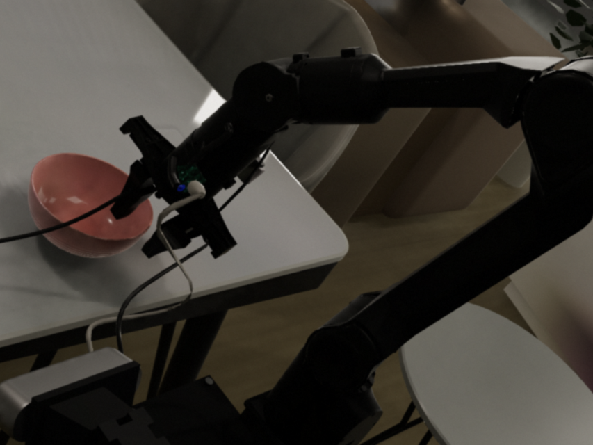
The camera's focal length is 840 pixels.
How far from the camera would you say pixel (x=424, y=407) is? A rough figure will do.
1.25 metres
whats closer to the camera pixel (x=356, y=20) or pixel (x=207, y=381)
Pixel (x=207, y=381)
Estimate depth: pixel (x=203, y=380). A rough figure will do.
0.87 metres
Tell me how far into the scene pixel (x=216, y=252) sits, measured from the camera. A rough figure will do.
0.80 metres
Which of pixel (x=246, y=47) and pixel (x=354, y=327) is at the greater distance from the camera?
Pixel (x=246, y=47)
